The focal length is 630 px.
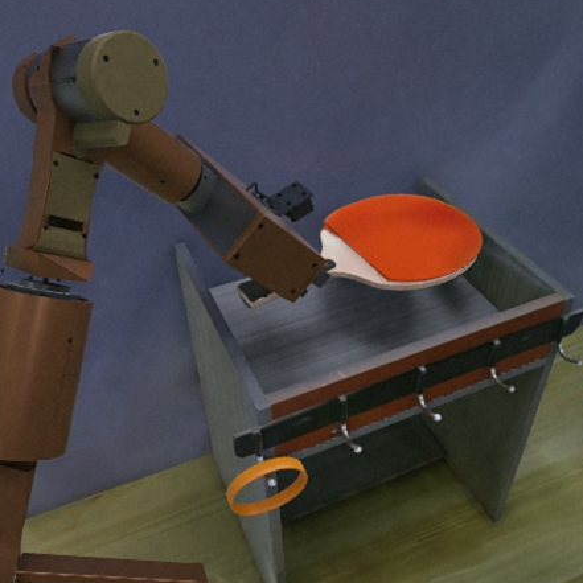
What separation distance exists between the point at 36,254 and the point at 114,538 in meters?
0.628

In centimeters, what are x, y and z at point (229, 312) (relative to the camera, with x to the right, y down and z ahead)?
(-7.0, 2.4, 71.1)

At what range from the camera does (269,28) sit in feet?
1.916

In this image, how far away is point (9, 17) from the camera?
0.483 m

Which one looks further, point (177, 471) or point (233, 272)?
point (177, 471)

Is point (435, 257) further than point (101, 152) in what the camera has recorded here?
Yes

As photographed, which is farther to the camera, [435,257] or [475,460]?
[475,460]

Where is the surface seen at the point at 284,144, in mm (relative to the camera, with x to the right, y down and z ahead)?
(-7, -158, 679)

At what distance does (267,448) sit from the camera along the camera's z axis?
53.6 centimetres

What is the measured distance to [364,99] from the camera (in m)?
0.683

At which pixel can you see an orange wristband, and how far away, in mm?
[239, 479], 526 mm

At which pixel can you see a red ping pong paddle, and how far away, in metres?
(382, 249), 0.624 metres

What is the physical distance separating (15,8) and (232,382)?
353 mm

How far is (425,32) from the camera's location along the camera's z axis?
65.7 cm

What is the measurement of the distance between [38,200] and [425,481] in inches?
28.27

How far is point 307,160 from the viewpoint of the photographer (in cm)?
70.5

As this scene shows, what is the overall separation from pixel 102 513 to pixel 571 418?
719 millimetres

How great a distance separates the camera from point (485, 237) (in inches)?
26.81

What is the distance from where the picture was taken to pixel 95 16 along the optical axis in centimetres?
51.1
